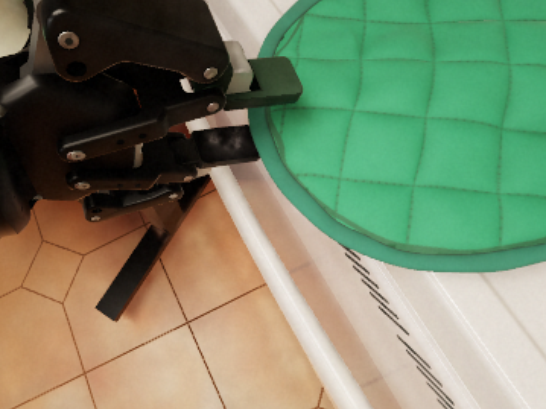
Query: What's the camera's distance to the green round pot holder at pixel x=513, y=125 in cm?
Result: The green round pot holder at pixel x=513, y=125 has a depth from the camera of 20.2 centimetres.
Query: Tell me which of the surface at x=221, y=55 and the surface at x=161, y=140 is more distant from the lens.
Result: Comparing the surface at x=221, y=55 with the surface at x=161, y=140, the object at greater depth is the surface at x=161, y=140.
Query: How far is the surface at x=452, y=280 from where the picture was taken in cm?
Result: Relative to the camera, the surface at x=452, y=280 sits at a depth of 17.9 centimetres.
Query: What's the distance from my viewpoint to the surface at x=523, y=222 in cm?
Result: Measured from the camera, the surface at x=523, y=222 is 18.1 centimetres away.
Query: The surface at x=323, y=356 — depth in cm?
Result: The surface at x=323, y=356 is at a depth of 22.6 centimetres.
